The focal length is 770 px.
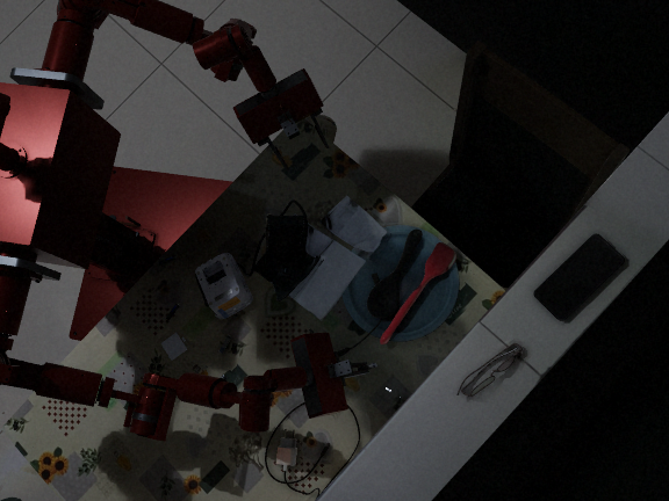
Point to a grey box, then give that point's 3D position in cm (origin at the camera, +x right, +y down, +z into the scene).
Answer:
(337,264), at (0.6, 3.1, 165.5)

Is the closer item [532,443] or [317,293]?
[317,293]

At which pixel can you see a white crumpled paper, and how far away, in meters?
(350,229), 1.771 meters

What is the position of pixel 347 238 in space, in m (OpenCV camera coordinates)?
(0.031, -0.028, 1.766)

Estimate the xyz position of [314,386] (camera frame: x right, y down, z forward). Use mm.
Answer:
(-40, 269, 1528)

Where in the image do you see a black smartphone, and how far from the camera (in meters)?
(591, 258), 1.438 meters

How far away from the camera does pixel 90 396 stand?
152.5cm

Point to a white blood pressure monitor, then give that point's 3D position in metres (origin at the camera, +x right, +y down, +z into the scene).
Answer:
(229, 303), at (-0.237, 0.119, 1.749)

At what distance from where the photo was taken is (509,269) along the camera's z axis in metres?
2.03

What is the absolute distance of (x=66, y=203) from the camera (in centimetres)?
149.7

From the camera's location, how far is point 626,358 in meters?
2.36

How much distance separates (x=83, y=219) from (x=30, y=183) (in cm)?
16.2

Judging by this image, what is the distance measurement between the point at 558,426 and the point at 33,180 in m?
1.68

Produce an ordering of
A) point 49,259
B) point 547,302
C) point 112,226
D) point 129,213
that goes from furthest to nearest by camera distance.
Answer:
point 129,213 → point 112,226 → point 49,259 → point 547,302

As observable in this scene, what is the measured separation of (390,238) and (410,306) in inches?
6.58

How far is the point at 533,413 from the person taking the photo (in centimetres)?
236.6

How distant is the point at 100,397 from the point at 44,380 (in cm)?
11.0

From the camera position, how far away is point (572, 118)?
158.3 centimetres

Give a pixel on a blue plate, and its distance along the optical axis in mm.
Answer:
[355,296], 1746 mm

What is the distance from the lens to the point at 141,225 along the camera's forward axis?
7.974 ft

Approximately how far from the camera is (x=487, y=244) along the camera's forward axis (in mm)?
2055

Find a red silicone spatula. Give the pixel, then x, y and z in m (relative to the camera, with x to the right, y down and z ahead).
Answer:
(433,266), at (0.220, 0.035, 1.714)

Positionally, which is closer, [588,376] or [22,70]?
[22,70]
